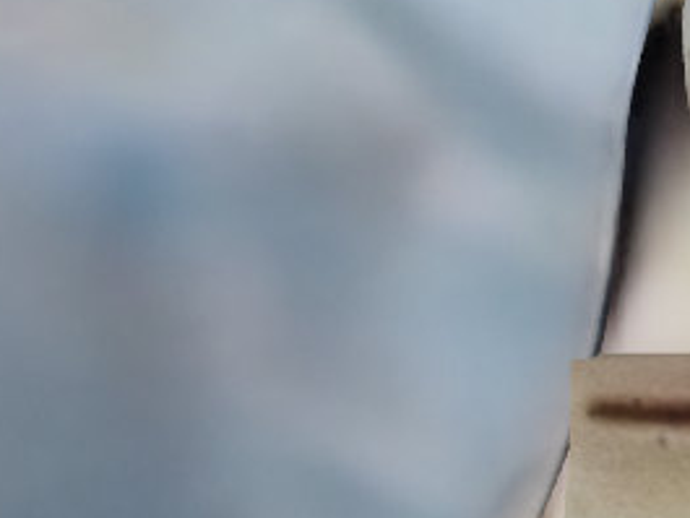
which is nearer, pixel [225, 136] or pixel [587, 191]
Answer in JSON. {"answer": "pixel [587, 191]"}
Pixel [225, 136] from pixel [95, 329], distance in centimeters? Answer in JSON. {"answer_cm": 7.7}
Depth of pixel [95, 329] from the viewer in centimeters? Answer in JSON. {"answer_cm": 44.1}
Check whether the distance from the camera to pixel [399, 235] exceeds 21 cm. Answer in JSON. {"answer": true}
